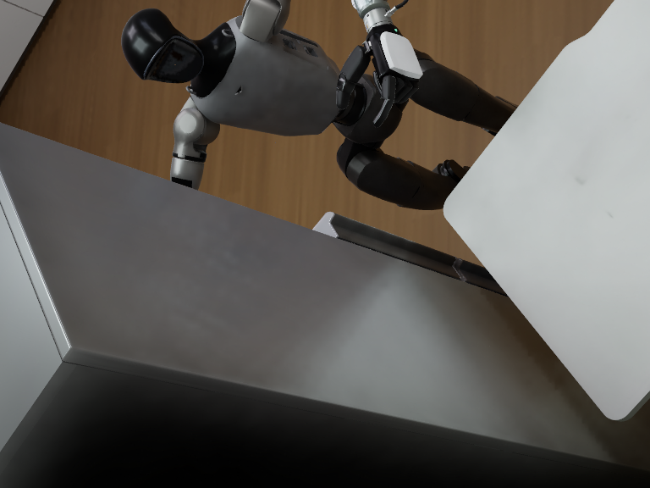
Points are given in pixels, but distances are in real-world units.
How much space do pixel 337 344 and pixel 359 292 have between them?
0.747 ft

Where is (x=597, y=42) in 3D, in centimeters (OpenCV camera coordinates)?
(49.3, -36.3, 215.3)

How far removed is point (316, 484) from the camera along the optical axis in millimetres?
1699

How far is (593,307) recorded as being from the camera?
202.3cm

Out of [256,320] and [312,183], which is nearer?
[256,320]

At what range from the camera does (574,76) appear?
7.130 feet

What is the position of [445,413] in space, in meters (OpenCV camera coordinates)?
(0.182, 0.254, 1.791)

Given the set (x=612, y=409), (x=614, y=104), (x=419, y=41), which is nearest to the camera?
(x=612, y=409)

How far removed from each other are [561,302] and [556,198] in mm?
194

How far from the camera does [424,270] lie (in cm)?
225.3

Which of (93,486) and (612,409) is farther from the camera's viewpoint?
(612,409)

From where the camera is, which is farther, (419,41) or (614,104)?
(419,41)

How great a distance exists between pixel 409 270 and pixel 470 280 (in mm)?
224

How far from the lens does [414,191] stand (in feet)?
8.74

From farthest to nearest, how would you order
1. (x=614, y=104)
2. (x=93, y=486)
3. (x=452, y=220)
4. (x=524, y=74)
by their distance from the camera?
1. (x=524, y=74)
2. (x=452, y=220)
3. (x=614, y=104)
4. (x=93, y=486)

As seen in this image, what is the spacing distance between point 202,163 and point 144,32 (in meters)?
0.33

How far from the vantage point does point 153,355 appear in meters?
1.41

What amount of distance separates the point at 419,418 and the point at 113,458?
47.2 centimetres

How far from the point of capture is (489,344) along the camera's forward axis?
2.15m

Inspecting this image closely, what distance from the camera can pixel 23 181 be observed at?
1.56m

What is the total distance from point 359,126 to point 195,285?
0.98m

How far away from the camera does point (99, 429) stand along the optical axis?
142.2 centimetres

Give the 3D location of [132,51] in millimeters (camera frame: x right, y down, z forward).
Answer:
(-357, -357, 2195)
